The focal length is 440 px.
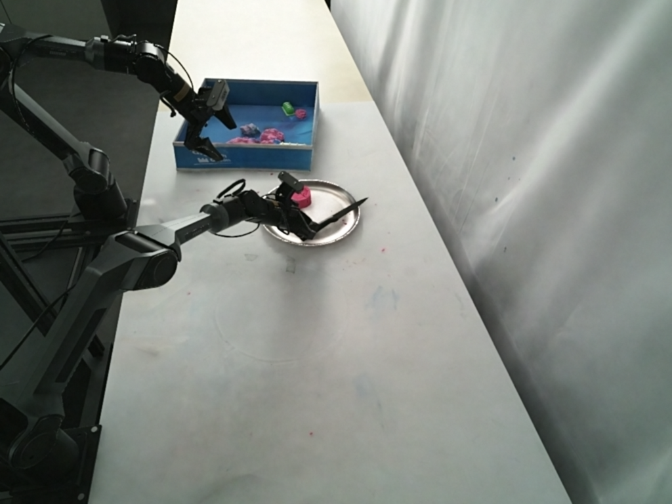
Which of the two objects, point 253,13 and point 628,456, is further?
point 253,13

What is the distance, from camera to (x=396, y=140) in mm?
1610

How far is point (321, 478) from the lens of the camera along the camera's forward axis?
2.354 ft

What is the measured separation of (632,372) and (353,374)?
0.454m

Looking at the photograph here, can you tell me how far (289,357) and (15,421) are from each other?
1.432 feet

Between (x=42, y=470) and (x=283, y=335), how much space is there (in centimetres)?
43.5

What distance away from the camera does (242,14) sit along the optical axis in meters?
2.166

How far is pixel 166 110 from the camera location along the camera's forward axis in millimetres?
1507

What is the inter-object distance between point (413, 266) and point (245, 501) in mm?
601

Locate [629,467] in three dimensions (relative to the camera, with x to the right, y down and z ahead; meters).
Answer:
(0.451, 0.332, 0.682)

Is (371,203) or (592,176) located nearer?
(592,176)

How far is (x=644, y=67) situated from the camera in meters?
0.621

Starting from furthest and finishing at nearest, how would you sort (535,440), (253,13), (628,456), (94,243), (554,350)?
(253,13), (94,243), (554,350), (535,440), (628,456)

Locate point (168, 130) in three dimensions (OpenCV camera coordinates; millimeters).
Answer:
(-535, -386, 1414)

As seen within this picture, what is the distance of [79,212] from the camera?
1.067 meters

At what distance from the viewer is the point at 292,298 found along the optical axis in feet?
3.180

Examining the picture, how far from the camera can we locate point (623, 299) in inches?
26.61
